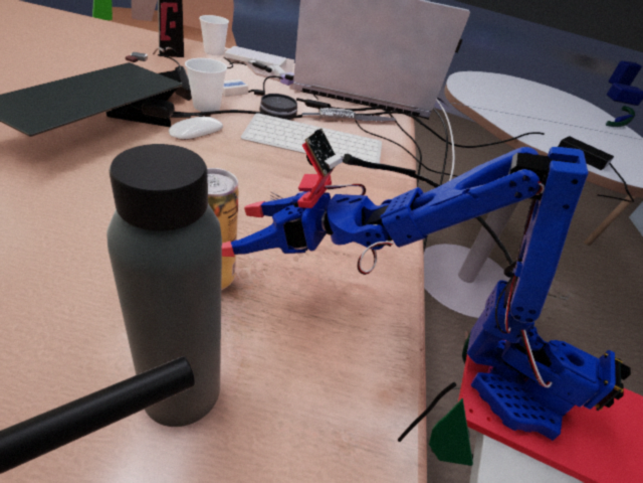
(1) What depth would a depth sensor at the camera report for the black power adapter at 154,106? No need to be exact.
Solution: 79 cm
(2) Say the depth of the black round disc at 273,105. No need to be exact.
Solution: 91 cm
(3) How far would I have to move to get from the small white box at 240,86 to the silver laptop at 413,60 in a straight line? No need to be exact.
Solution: 40 cm
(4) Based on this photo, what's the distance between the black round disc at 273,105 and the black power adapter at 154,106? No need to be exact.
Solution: 25 cm
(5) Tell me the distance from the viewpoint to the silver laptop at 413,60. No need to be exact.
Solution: 95 cm
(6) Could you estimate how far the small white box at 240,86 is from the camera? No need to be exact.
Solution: 97 cm
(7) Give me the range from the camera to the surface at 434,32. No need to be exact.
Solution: 89 cm
